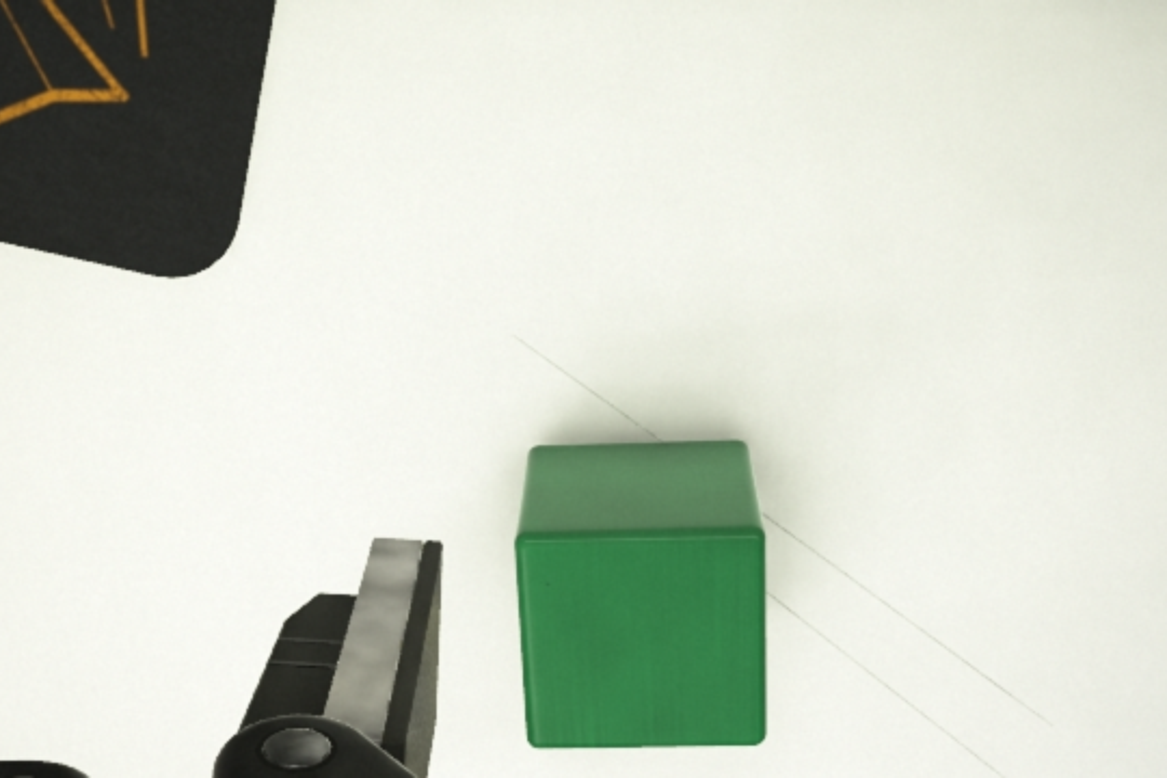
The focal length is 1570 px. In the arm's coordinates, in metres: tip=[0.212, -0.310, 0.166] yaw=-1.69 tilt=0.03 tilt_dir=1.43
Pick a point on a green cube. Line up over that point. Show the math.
Green cube: pixel (660, 528)
Where the gripper would land: (745, 209)
Offset right in the image ~ -0.015 m
Offset up in the image ~ -0.053 m
Image right, in the arm's axes = (cos(yaw), sin(yaw)) = (cos(-1.69), sin(-1.69)) = (-0.119, -0.993)
Image up, in the arm's axes = (-sin(yaw), cos(yaw)) = (0.993, -0.119)
Move = offset right * image right + offset up * image up = -0.015 * (-0.119, -0.993) + (-0.053) * (0.993, -0.119) = (-0.051, 0.021) m
Goal = tip + move = (0.212, -0.310) + (-0.051, 0.021) = (0.161, -0.289) m
Distance to move = sqrt((-0.051)**2 + 0.021**2) = 0.055 m
Lined up already (within 0.02 m)? 0.055 >= 0.02, so no
